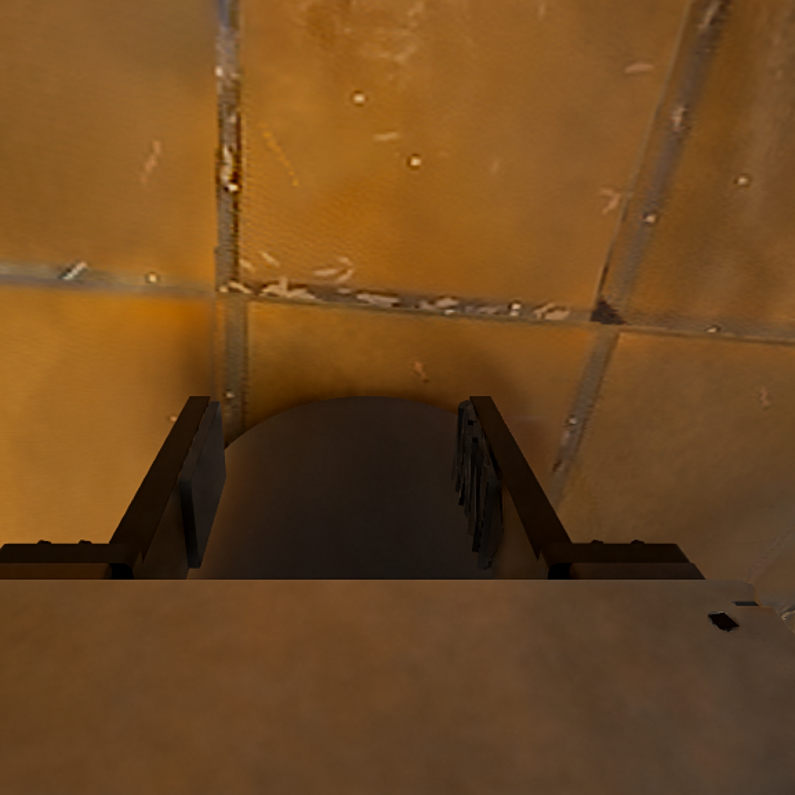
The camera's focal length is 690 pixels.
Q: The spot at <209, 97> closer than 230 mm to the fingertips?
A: no
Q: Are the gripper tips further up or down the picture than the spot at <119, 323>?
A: down
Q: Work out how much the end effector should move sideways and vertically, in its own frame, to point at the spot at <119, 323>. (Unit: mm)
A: 188 to the left; 87 down
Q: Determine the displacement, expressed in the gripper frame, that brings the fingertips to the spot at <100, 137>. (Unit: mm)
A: 177 to the left; 63 up; 353 forward
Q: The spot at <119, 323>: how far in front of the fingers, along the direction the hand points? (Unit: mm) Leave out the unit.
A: 371
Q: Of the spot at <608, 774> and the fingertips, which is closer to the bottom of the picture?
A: the spot at <608, 774>
